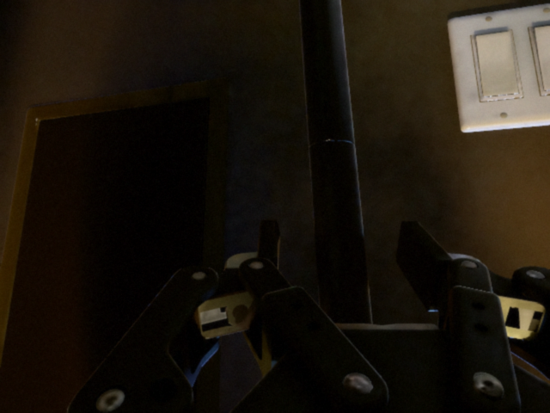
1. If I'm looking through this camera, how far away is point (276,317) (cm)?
9.4 centimeters
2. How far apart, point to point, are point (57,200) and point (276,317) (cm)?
39.8 centimeters
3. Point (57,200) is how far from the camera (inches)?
16.2 inches
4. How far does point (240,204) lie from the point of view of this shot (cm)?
36.1 centimeters
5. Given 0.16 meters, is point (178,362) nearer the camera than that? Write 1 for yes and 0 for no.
1
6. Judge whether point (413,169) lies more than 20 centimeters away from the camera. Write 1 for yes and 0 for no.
1
